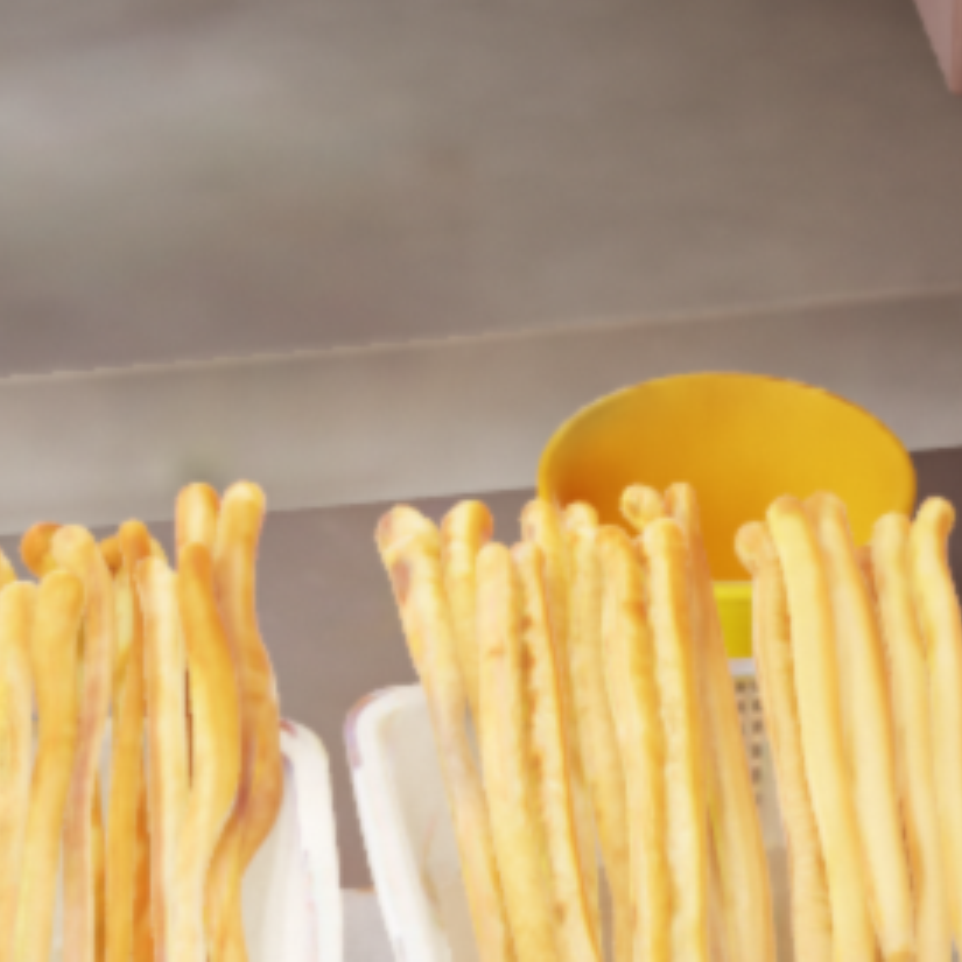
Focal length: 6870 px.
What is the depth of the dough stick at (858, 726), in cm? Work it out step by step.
Real size ≈ 6.1 cm
Edge pixels: (801, 735), (894, 721)
Size in the image = √((894 - 801)² + (735 - 721)²) = 94 px
Depth = focal length · real size / size in the image = 6870 · 6.1 / 94 = 445.8 cm
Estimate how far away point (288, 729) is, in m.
4.413
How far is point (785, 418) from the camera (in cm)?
595.5
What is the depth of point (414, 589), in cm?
446.1
